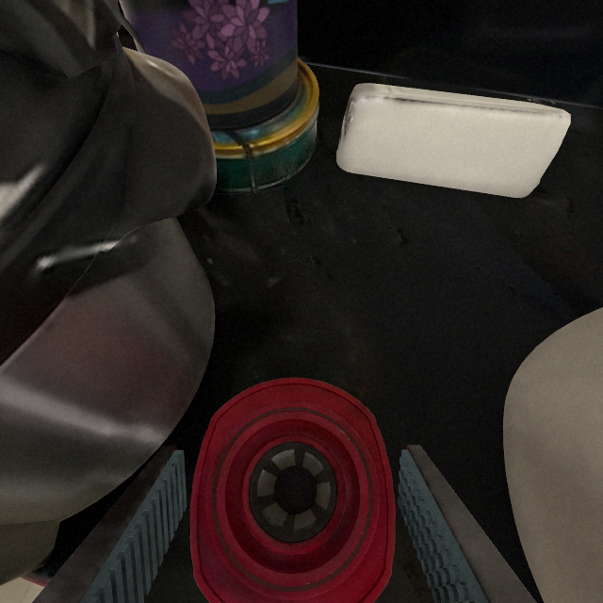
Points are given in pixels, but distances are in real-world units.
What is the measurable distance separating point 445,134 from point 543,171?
10.3cm

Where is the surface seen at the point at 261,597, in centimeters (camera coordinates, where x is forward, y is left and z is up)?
(12.6, 1.5, -10.8)

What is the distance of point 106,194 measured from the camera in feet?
0.346

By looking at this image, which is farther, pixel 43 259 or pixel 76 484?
pixel 76 484

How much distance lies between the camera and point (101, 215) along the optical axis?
10.4cm

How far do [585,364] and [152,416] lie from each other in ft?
0.679

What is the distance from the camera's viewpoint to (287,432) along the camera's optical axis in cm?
15.1

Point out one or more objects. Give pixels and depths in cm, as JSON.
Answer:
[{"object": "green round tin", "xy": [285, 149], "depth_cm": 32.9}]

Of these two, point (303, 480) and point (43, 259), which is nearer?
point (43, 259)

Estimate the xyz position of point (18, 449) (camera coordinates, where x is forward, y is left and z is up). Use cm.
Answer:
(12.5, 10.2, -5.4)

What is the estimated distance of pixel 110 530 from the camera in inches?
3.35

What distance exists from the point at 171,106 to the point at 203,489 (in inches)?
6.12

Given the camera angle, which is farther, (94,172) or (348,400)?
(348,400)

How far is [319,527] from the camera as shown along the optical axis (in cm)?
14.4

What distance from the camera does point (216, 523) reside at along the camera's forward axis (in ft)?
0.436

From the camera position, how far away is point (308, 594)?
0.125m

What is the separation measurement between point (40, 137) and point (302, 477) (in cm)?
22.3

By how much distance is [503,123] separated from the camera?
30.1 cm
